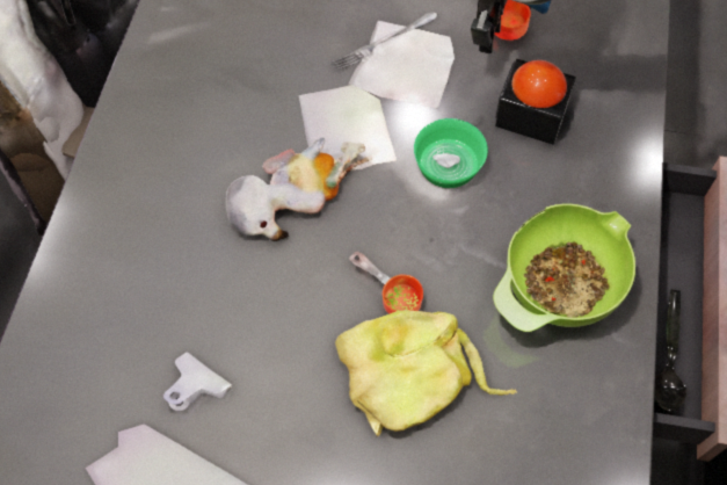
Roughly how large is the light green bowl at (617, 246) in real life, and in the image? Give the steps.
True size ~ 19.5 cm
Edges: (505, 271), (635, 258)
Size in pixels = sqrt((635 - 505)**2 + (271 - 258)**2) = 131 px
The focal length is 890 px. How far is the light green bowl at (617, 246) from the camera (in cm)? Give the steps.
Distance from the camera = focal length * true size / size in pixels = 890 * 19.5 / 131 = 132.5 cm
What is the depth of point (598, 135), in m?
1.507
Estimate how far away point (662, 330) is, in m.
1.484
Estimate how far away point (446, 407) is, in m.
1.280
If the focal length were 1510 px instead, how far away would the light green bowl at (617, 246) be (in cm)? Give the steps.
Distance from the camera = focal length * true size / size in pixels = 1510 * 19.5 / 131 = 224.8 cm
